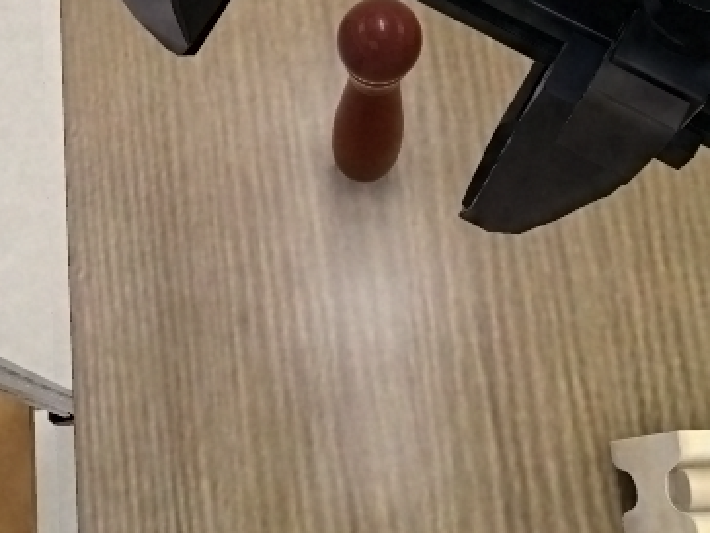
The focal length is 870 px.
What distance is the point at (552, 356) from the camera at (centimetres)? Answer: Its depth is about 23.2 cm.
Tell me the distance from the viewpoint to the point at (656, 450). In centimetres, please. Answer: 20.4 cm from the camera.
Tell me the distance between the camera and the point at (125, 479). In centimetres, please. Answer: That's 21.9 cm.
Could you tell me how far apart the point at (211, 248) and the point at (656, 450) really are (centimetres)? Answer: It comes to 12.1 cm.
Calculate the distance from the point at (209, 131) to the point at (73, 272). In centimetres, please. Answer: That's roughly 5.5 cm.
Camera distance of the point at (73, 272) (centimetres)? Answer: Estimated at 23.3 cm.
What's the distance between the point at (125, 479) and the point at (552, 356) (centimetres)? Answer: Around 11.5 cm, point to point.
